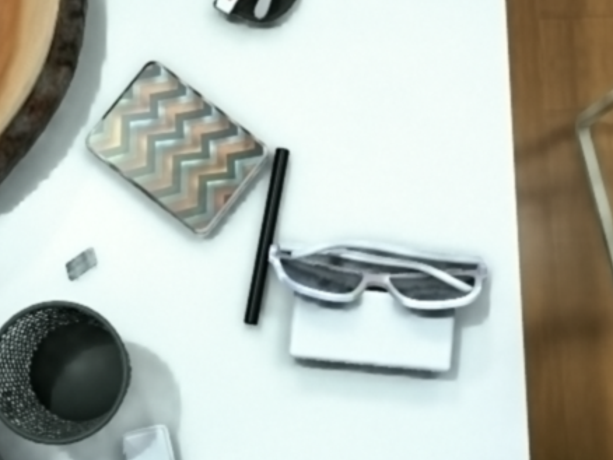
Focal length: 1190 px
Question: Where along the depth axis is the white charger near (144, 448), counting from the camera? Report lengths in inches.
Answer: 30.8

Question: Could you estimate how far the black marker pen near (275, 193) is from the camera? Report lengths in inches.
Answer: 32.5

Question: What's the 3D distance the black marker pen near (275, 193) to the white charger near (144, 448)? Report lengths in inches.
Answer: 7.7

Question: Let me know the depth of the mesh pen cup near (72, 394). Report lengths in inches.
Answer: 31.8

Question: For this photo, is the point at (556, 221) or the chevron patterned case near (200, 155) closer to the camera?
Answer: chevron patterned case near (200, 155)

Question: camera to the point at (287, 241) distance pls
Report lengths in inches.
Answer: 32.7

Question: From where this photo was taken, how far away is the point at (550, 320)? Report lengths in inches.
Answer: 62.5

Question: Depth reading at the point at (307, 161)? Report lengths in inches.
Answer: 33.0

